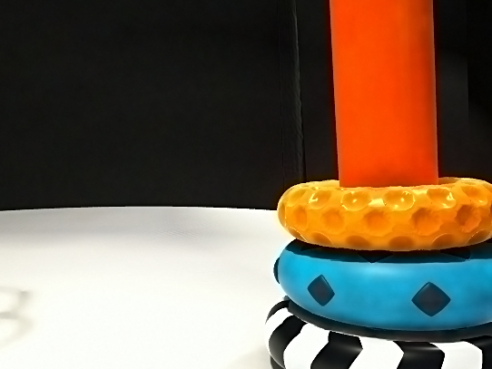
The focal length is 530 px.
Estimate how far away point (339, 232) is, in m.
0.19
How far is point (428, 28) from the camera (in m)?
0.20
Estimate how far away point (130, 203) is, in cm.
151.4
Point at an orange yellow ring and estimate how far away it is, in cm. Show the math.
Pixel: (334, 214)
Endpoints: (384, 187), (385, 250)
Apparent span = sqrt((385 - 384)**2 + (250 - 187)**2) = 63 px
Real span ~ 2.2 cm
Depth = focal length * real span / apparent span = 530 * 2.2 / 63 = 18.5 cm
